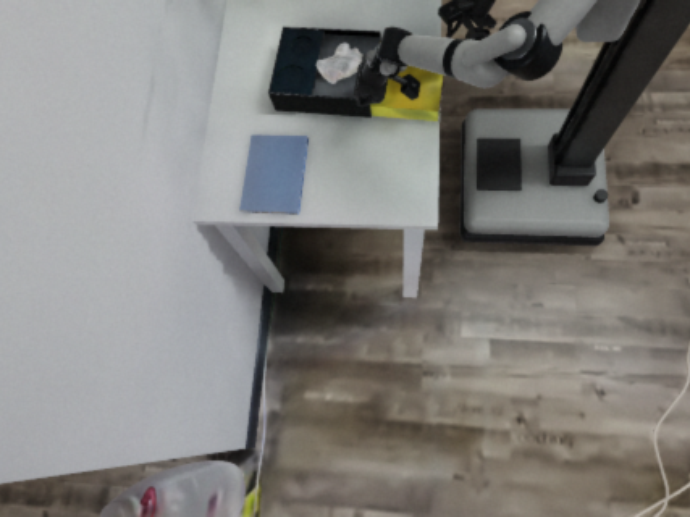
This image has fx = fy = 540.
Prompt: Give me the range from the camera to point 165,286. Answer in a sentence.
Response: From where the picture was taken, point 165,286 is about 1.21 metres away.

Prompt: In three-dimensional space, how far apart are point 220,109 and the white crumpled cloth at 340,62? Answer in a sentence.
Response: The distance of point 220,109 from the white crumpled cloth at 340,62 is about 0.34 metres.

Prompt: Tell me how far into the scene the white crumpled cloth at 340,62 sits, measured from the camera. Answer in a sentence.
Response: The scene depth at the white crumpled cloth at 340,62 is 1.33 metres.

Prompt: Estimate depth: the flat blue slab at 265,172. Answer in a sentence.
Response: The flat blue slab at 265,172 sits 1.35 metres from the camera.

